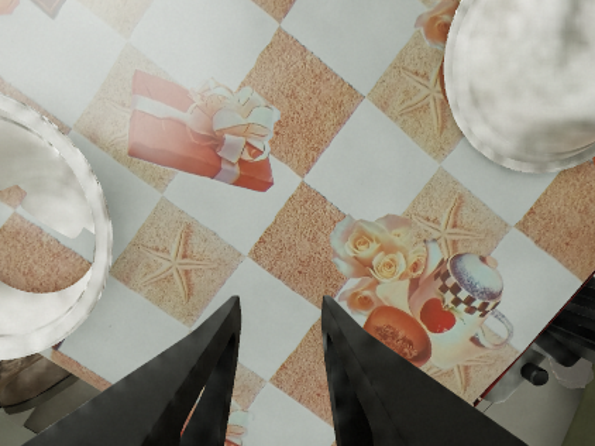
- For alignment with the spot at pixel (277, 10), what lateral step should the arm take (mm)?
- left: 3 millimetres
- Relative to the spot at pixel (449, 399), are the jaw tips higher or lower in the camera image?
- higher
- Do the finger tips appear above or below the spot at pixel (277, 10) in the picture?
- below
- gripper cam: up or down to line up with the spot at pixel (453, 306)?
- down
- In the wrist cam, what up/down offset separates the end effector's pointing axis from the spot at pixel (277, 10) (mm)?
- up: 121 millimetres
